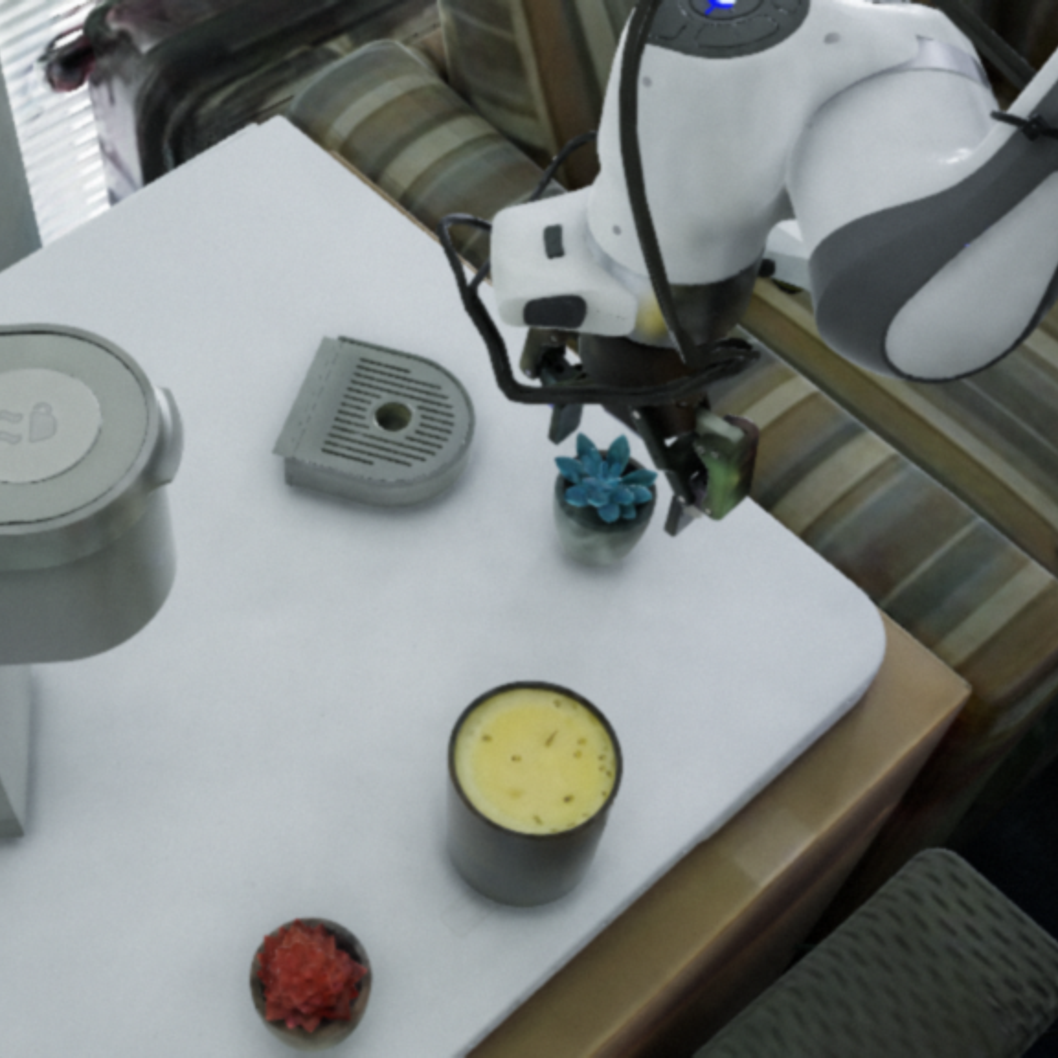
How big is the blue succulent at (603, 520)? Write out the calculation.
Physical size: about 7.3 cm
Endpoints: (602, 567), (607, 450)
Size in pixels = sqrt((607 - 602)^2 + (567 - 450)^2) = 117 px
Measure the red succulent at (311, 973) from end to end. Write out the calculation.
Physical size: about 6.6 cm
Endpoints: (311, 917), (311, 1052)
Size in pixels = 1052 - 917 = 135 px
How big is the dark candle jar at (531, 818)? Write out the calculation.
Physical size: about 12.5 cm
Endpoints: (528, 907), (538, 681)
Size in pixels = sqrt((538 - 528)^2 + (907 - 681)^2) = 226 px
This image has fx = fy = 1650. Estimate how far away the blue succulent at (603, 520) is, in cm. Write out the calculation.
Distance from the camera = focal length * physical size / size in pixels = 1650 * 7.3 / 117 = 102.9 cm
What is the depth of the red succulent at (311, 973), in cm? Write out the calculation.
Distance from the camera = focal length * physical size / size in pixels = 1650 * 6.6 / 135 = 80.7 cm
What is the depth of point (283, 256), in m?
1.16
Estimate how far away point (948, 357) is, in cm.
69.0
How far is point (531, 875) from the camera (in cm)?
85.1
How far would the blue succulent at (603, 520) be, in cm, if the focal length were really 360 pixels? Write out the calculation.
Distance from the camera = focal length * physical size / size in pixels = 360 * 7.3 / 117 = 22.5 cm
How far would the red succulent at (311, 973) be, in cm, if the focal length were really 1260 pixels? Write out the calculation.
Distance from the camera = focal length * physical size / size in pixels = 1260 * 6.6 / 135 = 61.6 cm
